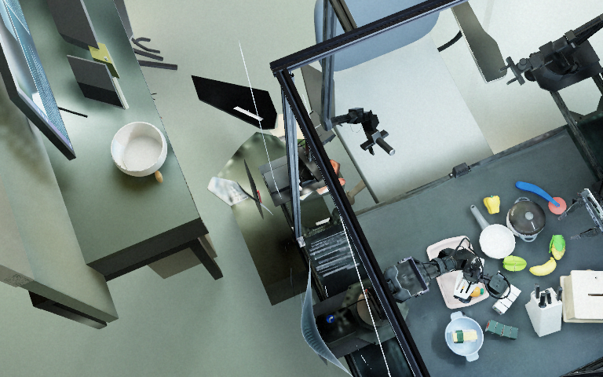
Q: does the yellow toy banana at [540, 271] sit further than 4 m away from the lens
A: No.
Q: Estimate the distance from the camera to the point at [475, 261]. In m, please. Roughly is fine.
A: 2.1 m.
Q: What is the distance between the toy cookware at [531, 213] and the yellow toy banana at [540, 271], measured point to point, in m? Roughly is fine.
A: 0.2 m.
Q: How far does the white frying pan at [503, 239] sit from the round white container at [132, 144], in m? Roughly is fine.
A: 1.3 m.
